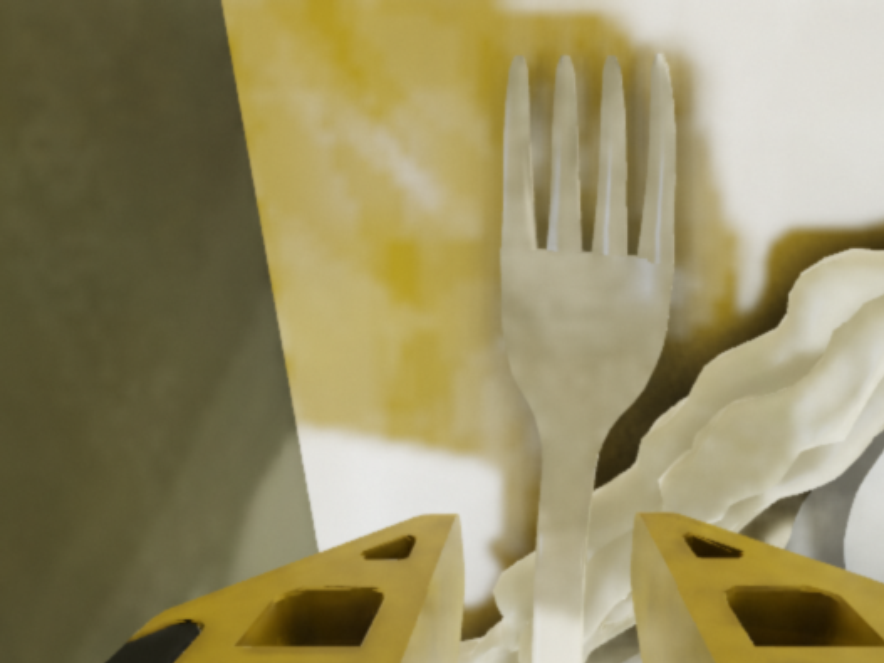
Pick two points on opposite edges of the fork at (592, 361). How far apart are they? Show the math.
Physical span ≈ 2.1 cm
Edge pixels: (508, 360), (657, 363)
Apparent span = √((657 - 508)² + (363 - 360)²) = 149 px
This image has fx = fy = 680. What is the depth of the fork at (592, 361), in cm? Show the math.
Depth = focal length × physical span / apparent span = 680 × 2.1 / 149 = 9.6 cm
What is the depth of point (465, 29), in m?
0.09
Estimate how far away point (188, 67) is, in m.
0.09
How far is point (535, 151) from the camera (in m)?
0.09
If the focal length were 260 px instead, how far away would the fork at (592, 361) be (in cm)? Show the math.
Depth = focal length × physical span / apparent span = 260 × 2.1 / 149 = 3.7 cm
